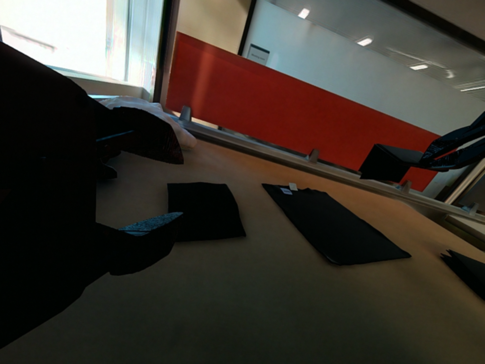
Q1. In the camera on the hand, the spot at 120,203 is how much up or down from the gripper center line in inches? A rough figure will do. Answer in JSON. Count down as positive.
A1. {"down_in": 1}

Q2. Gripper-to-black cloth at 326,220 alignment offset, please. In inches, please. A rough figure will do. Answer in JSON. Use signs: + is right and down.
A2. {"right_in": 10, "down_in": 4}

Q3. lateral offset of the spot at 298,360 from the gripper fingers in inches? A rough figure will do. Answer in JSON. Use signs: + is right.
A3. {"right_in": 5}

Q4. Along the hand's own axes, what displacement gets it to the spot at 308,222 in inches? A rough figure will do. Answer in JSON. Count right and down and forward as positive.
A4. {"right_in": 8, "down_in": 3, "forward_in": 11}

